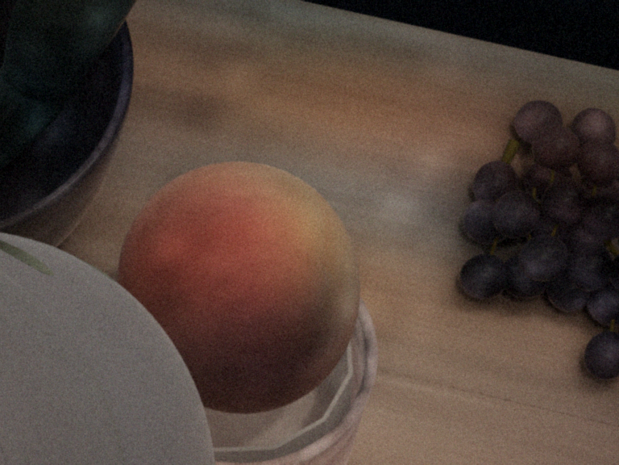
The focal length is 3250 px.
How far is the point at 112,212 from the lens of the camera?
1169 mm

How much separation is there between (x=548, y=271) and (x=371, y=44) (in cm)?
12.8

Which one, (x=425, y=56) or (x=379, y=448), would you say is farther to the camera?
(x=425, y=56)

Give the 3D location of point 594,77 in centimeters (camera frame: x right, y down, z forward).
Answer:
(10.6, -5.8, 120.5)

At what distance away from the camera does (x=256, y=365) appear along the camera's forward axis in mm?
950

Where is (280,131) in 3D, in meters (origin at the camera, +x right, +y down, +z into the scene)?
(-0.010, -0.037, 1.189)

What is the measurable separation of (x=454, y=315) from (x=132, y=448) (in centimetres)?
59.9

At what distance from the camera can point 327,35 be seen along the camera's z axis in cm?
121.2

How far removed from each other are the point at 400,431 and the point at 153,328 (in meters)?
0.522

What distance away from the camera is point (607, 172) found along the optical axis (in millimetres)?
1155

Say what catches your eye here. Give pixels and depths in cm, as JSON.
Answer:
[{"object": "orange round fruit", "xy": [191, 256], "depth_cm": 95.0}]

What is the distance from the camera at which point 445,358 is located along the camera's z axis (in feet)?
3.744

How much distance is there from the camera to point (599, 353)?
1127 mm

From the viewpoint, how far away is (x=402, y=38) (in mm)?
1212

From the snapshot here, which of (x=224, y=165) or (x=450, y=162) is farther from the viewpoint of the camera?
(x=450, y=162)

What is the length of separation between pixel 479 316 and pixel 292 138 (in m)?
0.100

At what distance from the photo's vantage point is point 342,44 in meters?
1.210

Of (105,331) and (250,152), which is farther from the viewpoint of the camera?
(250,152)
